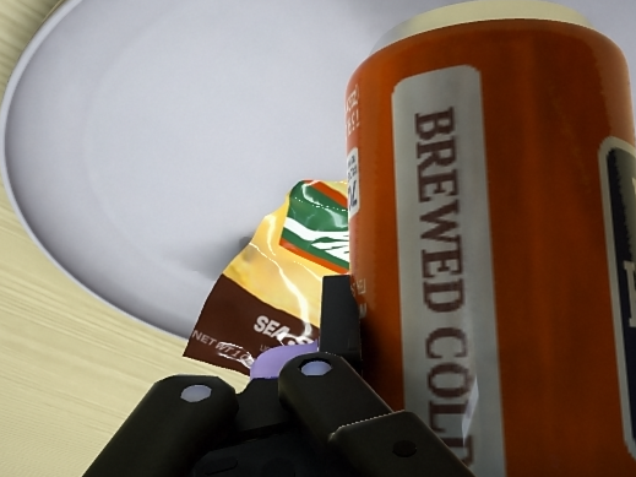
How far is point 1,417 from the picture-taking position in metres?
0.518

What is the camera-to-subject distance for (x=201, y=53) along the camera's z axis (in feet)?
0.825

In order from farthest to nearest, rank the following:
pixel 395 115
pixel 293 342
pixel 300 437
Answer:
pixel 293 342 → pixel 395 115 → pixel 300 437

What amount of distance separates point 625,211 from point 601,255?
1.2cm

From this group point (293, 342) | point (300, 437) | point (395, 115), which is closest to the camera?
point (300, 437)

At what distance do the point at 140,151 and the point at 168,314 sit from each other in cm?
11.1

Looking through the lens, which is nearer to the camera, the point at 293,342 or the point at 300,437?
the point at 300,437

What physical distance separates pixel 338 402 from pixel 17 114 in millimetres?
194

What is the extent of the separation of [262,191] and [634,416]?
0.198m

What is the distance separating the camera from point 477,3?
0.144 meters

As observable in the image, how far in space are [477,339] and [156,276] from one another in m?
0.253

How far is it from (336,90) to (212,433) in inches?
6.76

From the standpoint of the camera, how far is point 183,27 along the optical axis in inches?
9.58

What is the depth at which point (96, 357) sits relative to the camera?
1.449 ft

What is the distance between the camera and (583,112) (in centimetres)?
13.6

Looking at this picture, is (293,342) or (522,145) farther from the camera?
(293,342)

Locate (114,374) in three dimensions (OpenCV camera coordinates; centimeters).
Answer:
(-11.9, 8.0, 46.0)

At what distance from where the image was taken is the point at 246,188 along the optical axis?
1.002ft

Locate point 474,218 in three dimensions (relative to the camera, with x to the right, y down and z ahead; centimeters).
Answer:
(2.6, -0.3, 13.2)

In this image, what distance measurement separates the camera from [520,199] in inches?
5.16

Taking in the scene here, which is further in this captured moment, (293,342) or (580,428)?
(293,342)

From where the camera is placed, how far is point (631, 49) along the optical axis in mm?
246

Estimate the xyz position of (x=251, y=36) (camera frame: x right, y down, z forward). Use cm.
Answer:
(-2.1, -6.3, 24.5)
